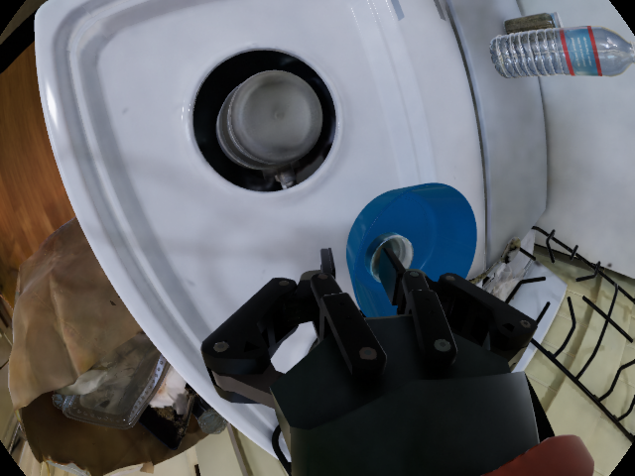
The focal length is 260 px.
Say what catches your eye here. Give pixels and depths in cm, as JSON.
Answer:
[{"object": "black metal rack", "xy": [535, 343], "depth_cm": 25.6}, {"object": "clear plastic water bottle", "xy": [535, 56], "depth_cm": 15.4}]

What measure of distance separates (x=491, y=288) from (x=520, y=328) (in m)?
0.360

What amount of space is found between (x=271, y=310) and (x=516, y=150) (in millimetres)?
368

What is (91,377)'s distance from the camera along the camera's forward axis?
0.686ft

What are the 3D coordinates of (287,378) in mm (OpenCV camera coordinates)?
(-9, 44, 72)

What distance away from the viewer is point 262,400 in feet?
0.240

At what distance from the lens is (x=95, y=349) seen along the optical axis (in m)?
0.176

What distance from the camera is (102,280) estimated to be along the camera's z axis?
0.850ft

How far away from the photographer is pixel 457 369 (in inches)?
2.70

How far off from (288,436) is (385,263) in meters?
0.118

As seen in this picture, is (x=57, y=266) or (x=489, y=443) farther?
(x=57, y=266)

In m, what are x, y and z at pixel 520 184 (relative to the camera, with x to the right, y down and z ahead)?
(0.298, -0.078, 0.294)

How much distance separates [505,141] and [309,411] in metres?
0.346

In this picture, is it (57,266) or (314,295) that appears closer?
(314,295)

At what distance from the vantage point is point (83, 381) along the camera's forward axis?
0.200 m

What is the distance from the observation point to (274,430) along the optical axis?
0.212m

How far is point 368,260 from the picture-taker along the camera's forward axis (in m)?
0.209

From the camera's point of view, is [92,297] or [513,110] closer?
[92,297]
